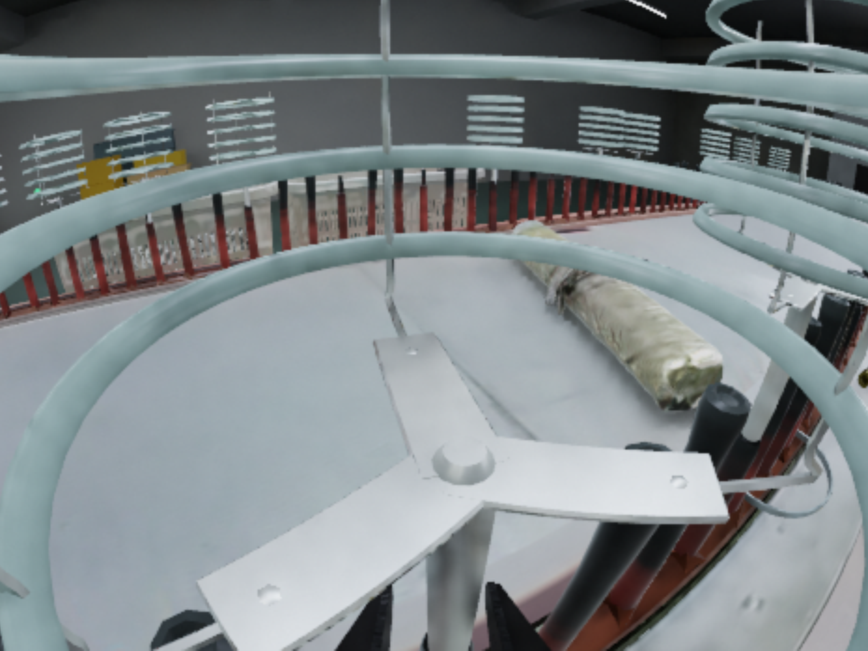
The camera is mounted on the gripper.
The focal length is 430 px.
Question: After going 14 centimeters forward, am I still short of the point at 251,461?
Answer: Yes

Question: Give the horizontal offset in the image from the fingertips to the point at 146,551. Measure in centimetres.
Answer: Left: 18.7 centimeters

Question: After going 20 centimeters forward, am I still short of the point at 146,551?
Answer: No

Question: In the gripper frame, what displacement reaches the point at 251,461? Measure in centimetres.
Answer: Left: 13.9 centimeters, then down: 7.3 centimeters, then forward: 20.3 centimeters

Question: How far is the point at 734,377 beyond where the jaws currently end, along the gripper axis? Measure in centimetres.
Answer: 28.9 centimeters

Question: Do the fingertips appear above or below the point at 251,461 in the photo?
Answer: Below

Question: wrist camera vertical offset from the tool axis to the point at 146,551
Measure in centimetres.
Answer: Down: 10.6 centimeters

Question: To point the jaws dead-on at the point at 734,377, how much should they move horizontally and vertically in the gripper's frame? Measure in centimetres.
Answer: Right: 32.5 centimeters, then down: 4.0 centimeters

